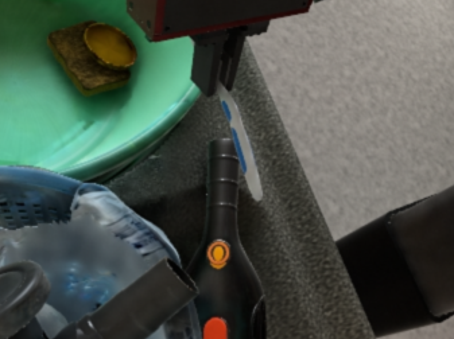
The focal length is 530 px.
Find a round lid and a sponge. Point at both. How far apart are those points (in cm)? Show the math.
Round lid: at (97, 42), depth: about 73.3 cm
Sponge: at (73, 59), depth: about 71.0 cm
Gap in the image plane: about 3.6 cm
Depth gap = 73.3 - 71.0 = 2.3 cm
Distance = sqrt(gap in the image plane^2 + depth gap^2) = sqrt(3.6^2 + 2.3^2) = 4.3 cm
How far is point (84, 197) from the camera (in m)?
0.352
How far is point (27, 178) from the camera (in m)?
0.361
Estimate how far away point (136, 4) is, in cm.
37.4
